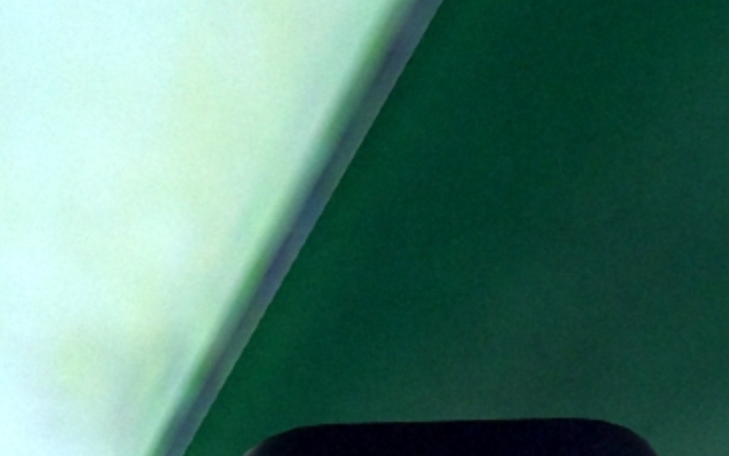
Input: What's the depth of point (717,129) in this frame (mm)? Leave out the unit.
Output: 112
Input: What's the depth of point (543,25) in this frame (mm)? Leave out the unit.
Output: 105
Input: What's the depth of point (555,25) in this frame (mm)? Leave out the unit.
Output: 105
